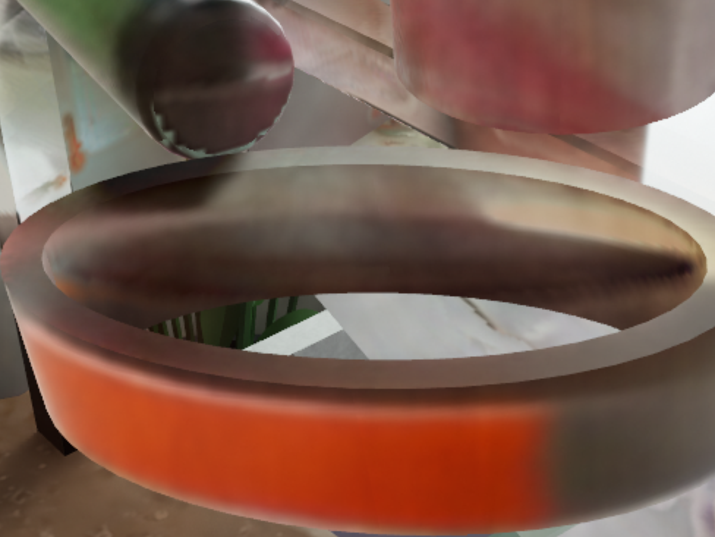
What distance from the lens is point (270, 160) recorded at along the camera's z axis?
0.531 feet

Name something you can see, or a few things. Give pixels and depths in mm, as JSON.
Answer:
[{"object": "green cylinder", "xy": [164, 33], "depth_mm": 184}, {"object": "tape roll", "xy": [265, 210], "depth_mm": 163}]

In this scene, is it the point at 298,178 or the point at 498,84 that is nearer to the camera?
the point at 298,178

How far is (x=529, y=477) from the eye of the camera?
0.132 m

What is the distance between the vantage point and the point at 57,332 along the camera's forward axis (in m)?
0.138

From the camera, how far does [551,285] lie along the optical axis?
0.530 feet

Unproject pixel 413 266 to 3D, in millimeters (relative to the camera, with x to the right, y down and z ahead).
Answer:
(6, 0, 166)

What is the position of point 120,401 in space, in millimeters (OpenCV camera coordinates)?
(-21, 12, 137)

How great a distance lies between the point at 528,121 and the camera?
0.197 metres

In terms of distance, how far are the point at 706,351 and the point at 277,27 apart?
0.079 meters

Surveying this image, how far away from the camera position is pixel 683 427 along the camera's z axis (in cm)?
13.4

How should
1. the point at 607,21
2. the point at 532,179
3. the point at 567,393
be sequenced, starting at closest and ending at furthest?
the point at 567,393, the point at 532,179, the point at 607,21

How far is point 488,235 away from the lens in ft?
0.529

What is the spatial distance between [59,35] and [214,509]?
0.307ft

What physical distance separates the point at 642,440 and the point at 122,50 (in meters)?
0.087

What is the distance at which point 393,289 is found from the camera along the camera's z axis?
168 mm

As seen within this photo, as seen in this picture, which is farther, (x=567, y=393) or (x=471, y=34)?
(x=471, y=34)
